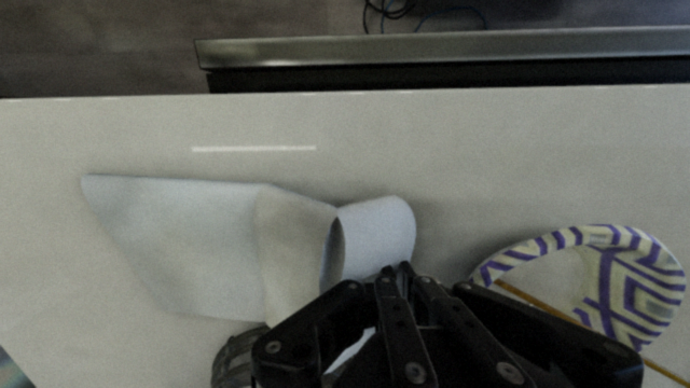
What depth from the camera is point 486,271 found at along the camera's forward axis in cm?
13.8

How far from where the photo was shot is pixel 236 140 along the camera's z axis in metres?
0.147

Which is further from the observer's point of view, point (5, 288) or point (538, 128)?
point (5, 288)

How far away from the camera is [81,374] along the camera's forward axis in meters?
0.239

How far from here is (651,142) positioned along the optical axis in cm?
14.4

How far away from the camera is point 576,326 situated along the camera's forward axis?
0.082 metres

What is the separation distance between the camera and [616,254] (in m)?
0.149

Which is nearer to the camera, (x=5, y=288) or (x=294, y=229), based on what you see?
(x=294, y=229)

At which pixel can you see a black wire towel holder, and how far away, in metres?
[231,374], 0.186 metres

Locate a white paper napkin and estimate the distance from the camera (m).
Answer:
(168,230), 0.157 m

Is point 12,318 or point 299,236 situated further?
point 12,318

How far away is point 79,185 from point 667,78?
0.469 m

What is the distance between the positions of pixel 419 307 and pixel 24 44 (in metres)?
1.675

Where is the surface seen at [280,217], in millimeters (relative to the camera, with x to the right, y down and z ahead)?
(-39, 14, 130)

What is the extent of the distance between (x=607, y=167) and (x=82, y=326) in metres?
0.470

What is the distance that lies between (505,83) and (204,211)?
25.4 centimetres

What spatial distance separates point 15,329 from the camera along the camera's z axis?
0.215m

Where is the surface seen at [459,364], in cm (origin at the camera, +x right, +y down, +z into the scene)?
(3.6, 5.4, 6.8)

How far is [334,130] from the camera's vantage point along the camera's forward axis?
0.143 meters
